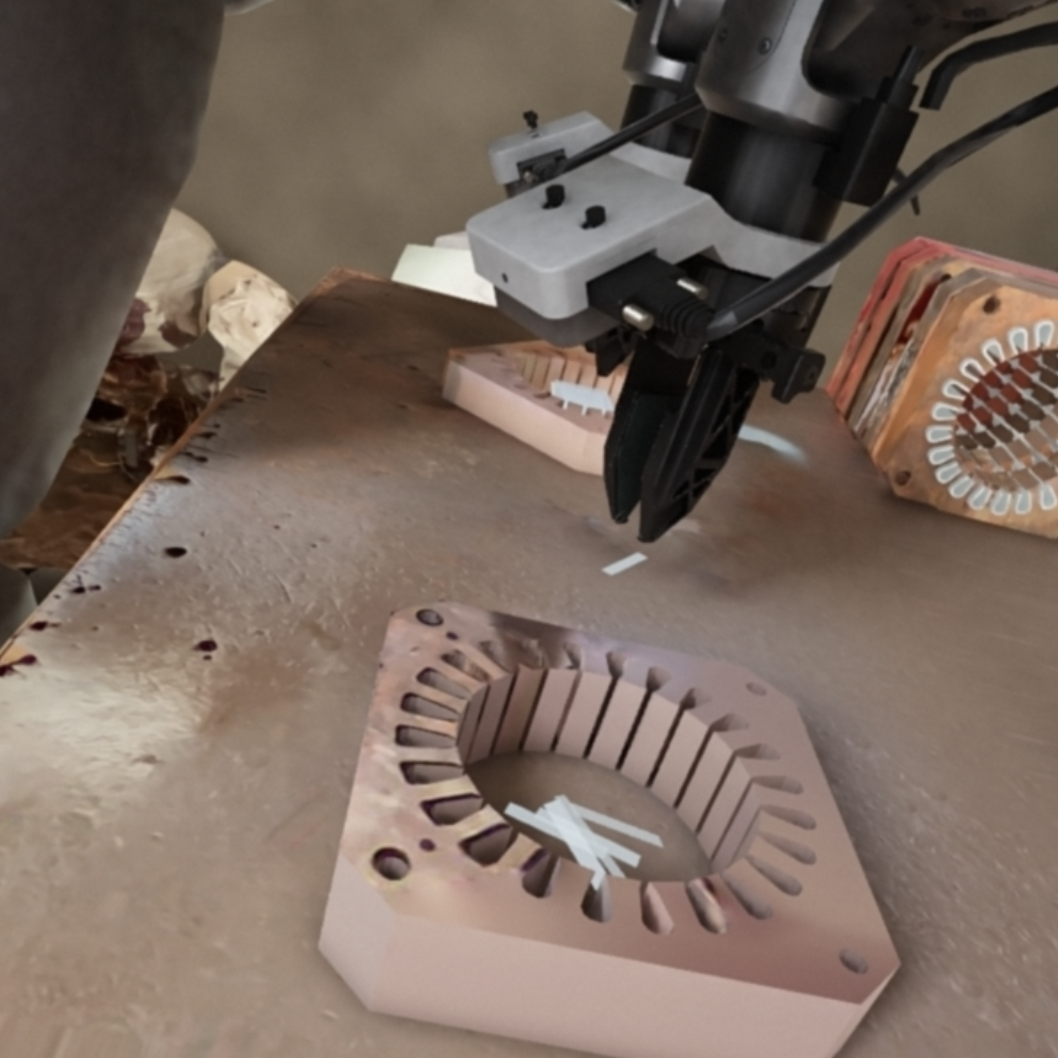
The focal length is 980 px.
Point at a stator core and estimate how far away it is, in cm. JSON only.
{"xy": [994, 307], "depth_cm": 53.7}
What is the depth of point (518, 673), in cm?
28.5
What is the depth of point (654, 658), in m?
0.308
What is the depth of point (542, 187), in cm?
29.8
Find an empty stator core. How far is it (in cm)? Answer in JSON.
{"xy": [758, 959], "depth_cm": 21.2}
